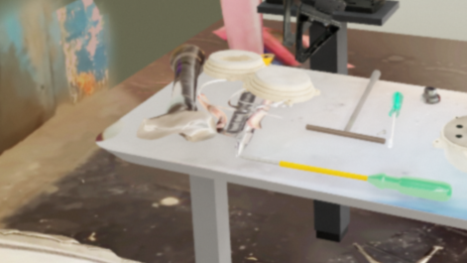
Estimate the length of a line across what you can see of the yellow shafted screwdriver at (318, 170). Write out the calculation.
Actual span ≈ 27.5 cm
Endpoints: (239, 157), (452, 193)
Span in the image = √((452 - 239)² + (193 - 157)²) = 216 px
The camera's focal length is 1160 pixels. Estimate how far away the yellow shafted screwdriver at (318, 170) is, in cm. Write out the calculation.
Depth = focal length × actual span / span in the image = 1160 × 27.5 / 216 = 147.7 cm
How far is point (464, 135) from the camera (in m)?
1.446
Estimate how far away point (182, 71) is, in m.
1.726
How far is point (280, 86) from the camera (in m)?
1.664
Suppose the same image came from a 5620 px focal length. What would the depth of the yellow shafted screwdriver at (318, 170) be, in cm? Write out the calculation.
Depth = focal length × actual span / span in the image = 5620 × 27.5 / 216 = 715.5 cm
